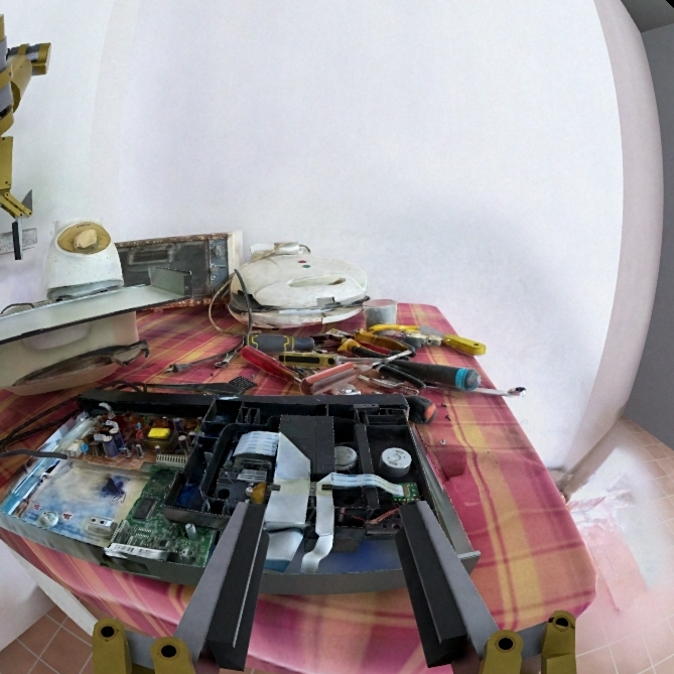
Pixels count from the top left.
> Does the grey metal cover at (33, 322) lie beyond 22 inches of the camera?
no
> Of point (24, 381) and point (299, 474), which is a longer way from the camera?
point (24, 381)
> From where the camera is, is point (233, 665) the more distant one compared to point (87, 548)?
no
